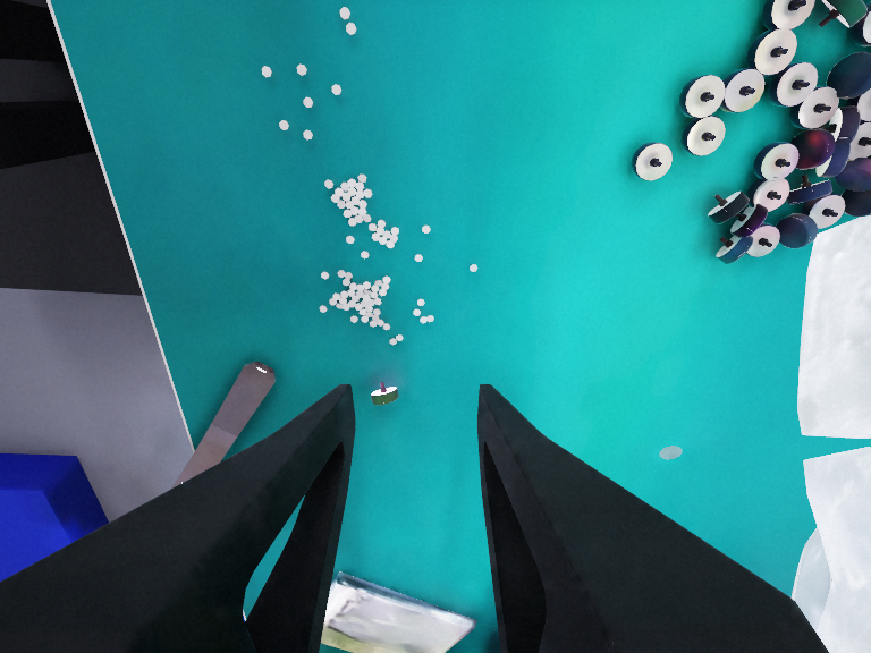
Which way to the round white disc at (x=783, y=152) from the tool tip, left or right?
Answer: Hmm, right.
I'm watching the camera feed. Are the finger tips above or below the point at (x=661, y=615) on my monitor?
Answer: In the image, the finger tips are above the point at (x=661, y=615).
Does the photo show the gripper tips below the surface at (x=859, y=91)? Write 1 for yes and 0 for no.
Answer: 1.
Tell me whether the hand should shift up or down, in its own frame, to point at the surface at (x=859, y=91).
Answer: The gripper should go up.
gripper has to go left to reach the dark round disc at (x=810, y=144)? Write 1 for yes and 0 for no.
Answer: 0
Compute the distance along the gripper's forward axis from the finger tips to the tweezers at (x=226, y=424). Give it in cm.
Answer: 2.0 centimetres.
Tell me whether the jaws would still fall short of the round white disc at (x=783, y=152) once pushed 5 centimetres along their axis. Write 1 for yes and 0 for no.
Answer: 0
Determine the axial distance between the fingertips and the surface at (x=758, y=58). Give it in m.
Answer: Looks like 0.021 metres.
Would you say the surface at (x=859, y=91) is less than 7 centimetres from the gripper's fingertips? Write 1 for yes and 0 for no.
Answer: 0
